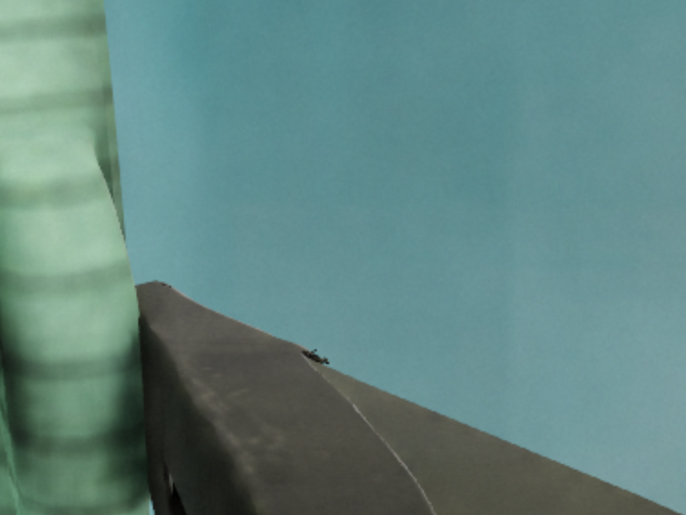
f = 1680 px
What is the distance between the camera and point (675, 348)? 51.6 cm
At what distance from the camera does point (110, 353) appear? 14.6 cm
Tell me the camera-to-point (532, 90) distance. 51.8 cm
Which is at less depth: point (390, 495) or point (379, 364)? point (390, 495)
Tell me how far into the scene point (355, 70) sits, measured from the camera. 53.2 cm
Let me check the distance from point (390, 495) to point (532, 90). 42.8 cm
